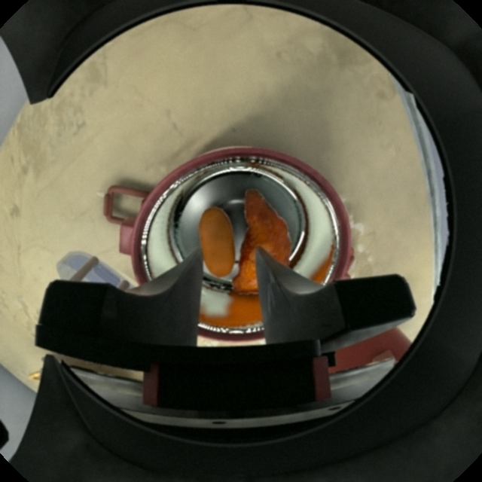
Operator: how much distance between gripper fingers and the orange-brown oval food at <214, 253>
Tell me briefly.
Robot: Approximately 3.3 cm.
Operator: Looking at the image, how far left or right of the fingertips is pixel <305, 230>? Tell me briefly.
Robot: Looks like 6.7 cm to the right.
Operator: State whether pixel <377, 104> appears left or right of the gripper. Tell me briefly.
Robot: Right, judging by the image.
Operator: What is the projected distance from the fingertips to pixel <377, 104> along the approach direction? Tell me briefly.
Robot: About 9.5 cm, forward only.
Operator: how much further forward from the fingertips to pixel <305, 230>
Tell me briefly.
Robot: 2.8 cm.
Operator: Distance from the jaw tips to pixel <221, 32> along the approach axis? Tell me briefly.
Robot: That'd be 11.3 cm.
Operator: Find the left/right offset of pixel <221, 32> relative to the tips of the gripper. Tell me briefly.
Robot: About 0.1 cm to the left.
